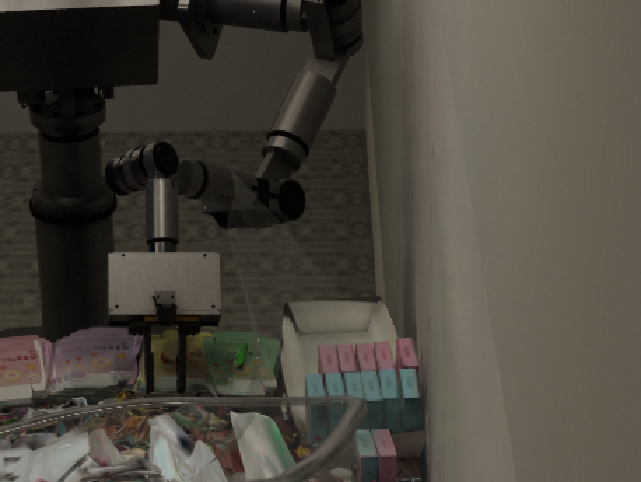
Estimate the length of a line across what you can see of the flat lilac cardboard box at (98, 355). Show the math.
Real size ≈ 8.3 cm
Edge pixels: (71, 355), (134, 355)
Apparent size = 134 − 71 = 63 px
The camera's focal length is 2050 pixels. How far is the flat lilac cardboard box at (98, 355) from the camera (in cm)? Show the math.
Depth = focal length × real size ÷ apparent size = 2050 × 8.3 ÷ 63 = 270.1 cm
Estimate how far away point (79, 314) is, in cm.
343.4
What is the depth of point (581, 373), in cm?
107.4
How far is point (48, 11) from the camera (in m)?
2.961
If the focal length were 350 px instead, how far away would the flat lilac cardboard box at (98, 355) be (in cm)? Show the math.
Depth = focal length × real size ÷ apparent size = 350 × 8.3 ÷ 63 = 46.1 cm
